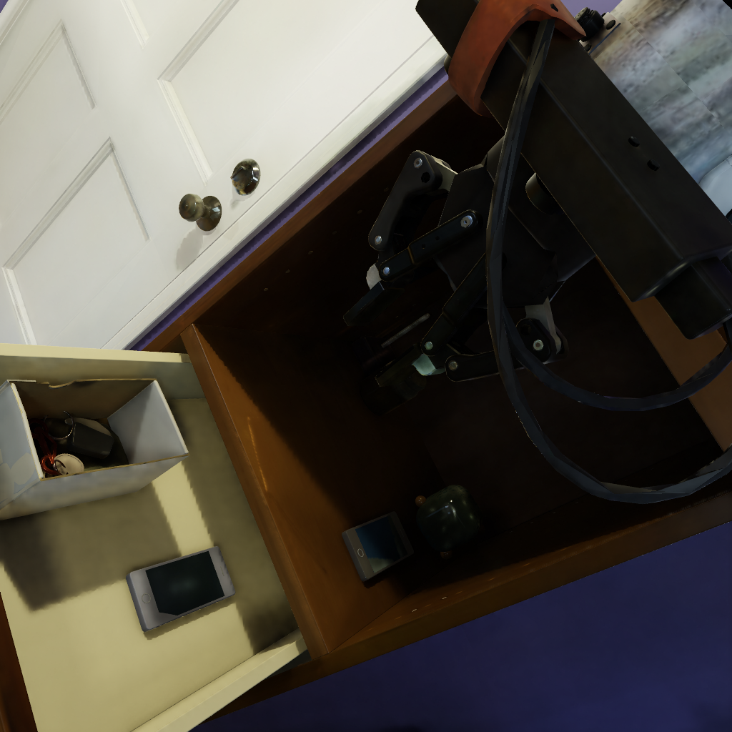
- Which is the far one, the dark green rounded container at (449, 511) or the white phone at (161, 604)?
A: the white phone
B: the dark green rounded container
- B
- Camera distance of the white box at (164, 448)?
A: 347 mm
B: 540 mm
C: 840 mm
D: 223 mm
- B
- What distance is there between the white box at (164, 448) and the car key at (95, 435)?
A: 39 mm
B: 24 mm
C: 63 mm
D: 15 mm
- C
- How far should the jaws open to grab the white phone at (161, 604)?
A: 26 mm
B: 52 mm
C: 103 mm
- B
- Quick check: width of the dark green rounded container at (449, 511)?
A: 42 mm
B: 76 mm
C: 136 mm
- B
